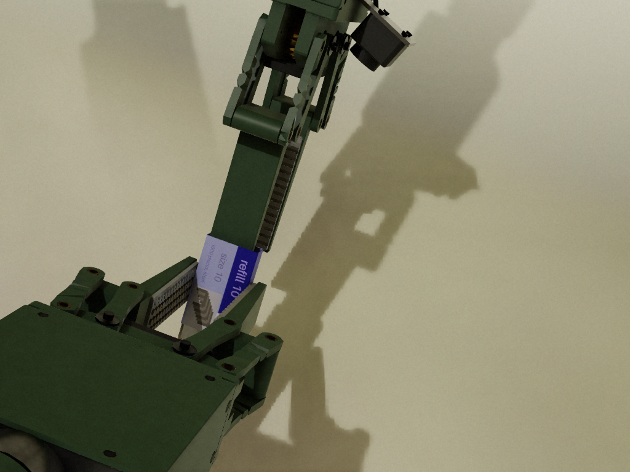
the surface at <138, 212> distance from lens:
710mm
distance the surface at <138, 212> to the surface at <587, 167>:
302mm
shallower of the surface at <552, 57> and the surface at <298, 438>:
the surface at <298, 438>
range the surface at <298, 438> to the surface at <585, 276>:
214mm
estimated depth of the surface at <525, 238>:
714mm
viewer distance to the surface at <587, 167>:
739mm
